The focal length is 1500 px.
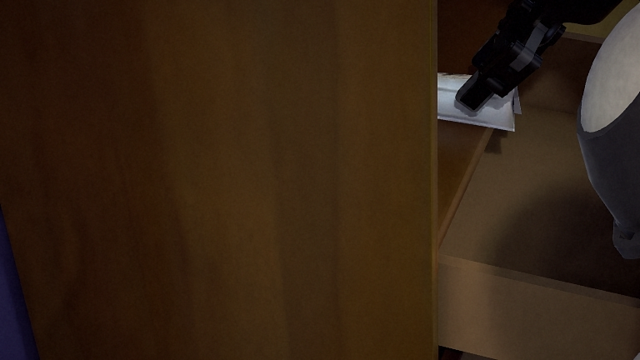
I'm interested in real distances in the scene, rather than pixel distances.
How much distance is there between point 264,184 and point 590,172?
56.2 centimetres

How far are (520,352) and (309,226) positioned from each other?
19.7 cm

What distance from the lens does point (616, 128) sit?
56.9cm

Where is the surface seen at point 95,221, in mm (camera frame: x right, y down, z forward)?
(-186, 34, 1238)

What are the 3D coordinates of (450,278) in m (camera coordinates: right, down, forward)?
(0.101, 0.076, 1.157)

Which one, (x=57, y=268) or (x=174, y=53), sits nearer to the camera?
(x=174, y=53)

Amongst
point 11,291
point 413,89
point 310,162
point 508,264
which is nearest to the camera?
point 413,89

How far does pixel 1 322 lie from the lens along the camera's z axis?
1.358m

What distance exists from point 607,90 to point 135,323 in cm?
79.5

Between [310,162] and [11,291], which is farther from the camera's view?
[11,291]

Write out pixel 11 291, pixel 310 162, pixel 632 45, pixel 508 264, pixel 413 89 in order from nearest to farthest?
pixel 632 45, pixel 413 89, pixel 310 162, pixel 508 264, pixel 11 291

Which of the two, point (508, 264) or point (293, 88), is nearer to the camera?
point (293, 88)

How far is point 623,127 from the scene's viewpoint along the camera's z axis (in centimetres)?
56.5

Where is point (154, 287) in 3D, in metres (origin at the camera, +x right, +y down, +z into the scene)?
(-0.140, 0.091, 1.265)

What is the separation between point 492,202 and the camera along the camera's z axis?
1.332 metres

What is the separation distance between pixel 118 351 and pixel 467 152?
0.374 metres

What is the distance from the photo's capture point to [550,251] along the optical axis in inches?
50.44

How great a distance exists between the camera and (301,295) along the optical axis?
3.945 ft

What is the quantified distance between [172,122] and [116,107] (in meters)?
0.047

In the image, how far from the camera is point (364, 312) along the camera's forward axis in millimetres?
1188

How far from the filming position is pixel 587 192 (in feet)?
4.389

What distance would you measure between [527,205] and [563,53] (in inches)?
6.13

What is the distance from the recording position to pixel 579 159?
1373 millimetres
